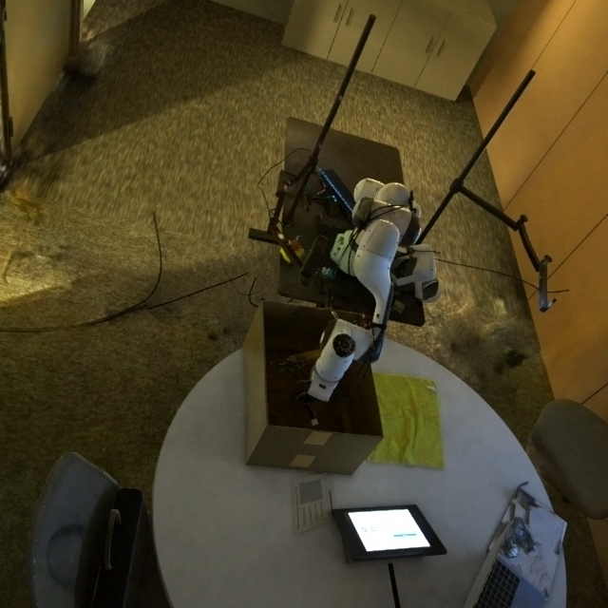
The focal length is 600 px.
> How far back from the lens is the black tablet at 358,530?
~1.77 m
> How far back from the lens is the silver laptop at 495,577?
~1.86 m
> How far back from the lens is the printed paper card at 307,511?
~1.82 m
> How far back from the lens is the point at 206,485?
~1.77 m
> How far back from the lens is the point at 492,371?
~3.45 m
